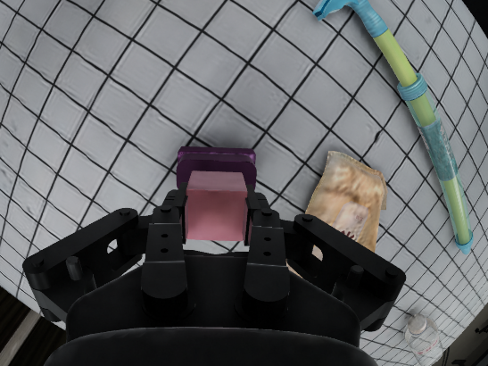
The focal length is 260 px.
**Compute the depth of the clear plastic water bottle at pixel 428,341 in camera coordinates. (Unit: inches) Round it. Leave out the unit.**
9

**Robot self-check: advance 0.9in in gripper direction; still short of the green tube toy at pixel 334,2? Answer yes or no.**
yes

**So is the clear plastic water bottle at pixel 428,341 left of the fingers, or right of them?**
right

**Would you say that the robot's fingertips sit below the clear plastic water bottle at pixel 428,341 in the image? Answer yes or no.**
no

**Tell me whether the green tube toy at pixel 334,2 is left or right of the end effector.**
right

